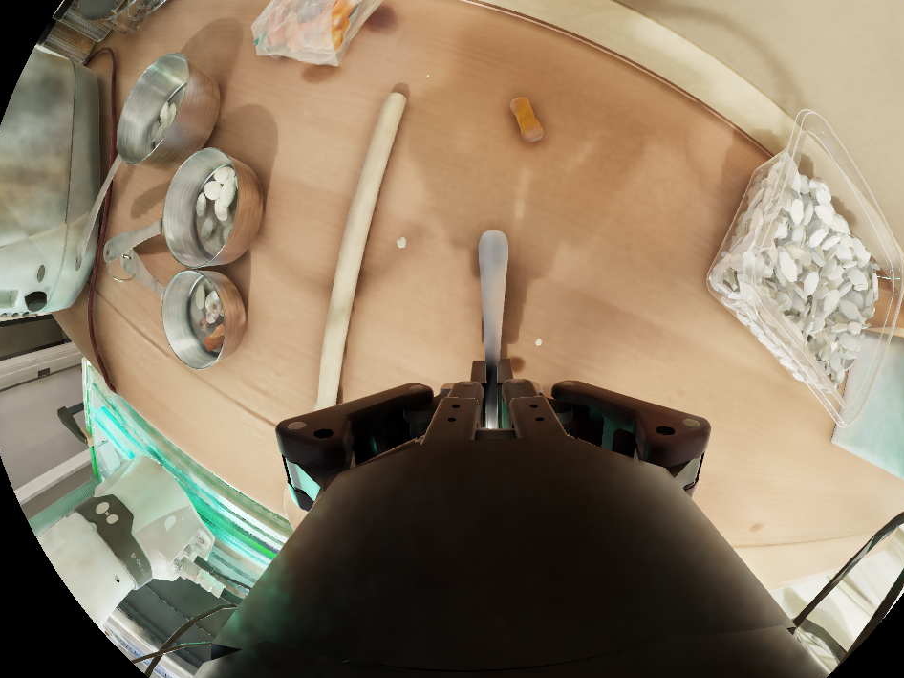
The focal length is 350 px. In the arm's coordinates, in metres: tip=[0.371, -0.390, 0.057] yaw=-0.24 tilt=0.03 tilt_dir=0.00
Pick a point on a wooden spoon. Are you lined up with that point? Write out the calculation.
Wooden spoon: pixel (383, 149)
Where the gripper would land: (490, 369)
Offset right in the picture ≈ -0.058 m
Offset up in the picture ≈ 0.121 m
Picture right, in the arm's axes = (cos(yaw), sin(yaw)) = (cos(-0.24), sin(-0.24)) = (0.971, -0.238)
Picture up, in the arm's axes = (-sin(yaw), cos(yaw)) = (0.238, 0.971)
Move = offset right × picture right + offset up × picture up = -0.058 × (0.971, -0.238) + 0.121 × (0.238, 0.971) = (-0.028, 0.131) m
Target = tip + move = (0.371, -0.390) + (-0.028, 0.131) = (0.343, -0.259) m
Length of the move = √((-0.028)² + 0.131²) = 0.134 m
Lined up (within 0.02 m)? 0.134 ≥ 0.02, so no
